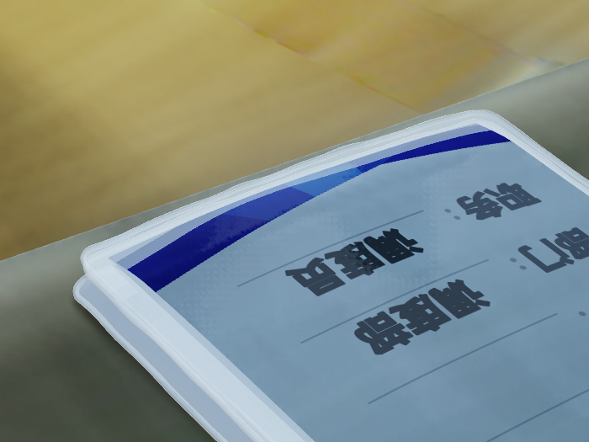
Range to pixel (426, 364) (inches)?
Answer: 9.2in
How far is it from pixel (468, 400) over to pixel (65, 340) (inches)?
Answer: 2.1in
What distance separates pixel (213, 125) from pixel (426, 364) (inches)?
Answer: 4.0in
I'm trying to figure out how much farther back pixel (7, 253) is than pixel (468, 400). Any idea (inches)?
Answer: 2.4in
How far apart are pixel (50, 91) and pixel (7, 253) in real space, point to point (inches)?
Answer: 1.8in
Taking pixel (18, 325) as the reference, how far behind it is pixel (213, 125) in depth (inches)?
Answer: 3.1in
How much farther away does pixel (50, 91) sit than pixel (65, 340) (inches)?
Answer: 3.3in
